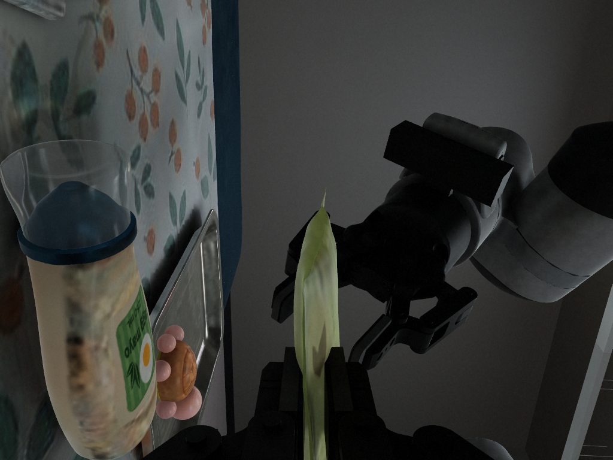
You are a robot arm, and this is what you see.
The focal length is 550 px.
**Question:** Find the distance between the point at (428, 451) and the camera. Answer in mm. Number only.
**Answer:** 130

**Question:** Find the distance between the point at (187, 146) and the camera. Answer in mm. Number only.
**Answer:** 517

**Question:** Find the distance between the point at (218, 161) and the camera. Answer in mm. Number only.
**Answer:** 679

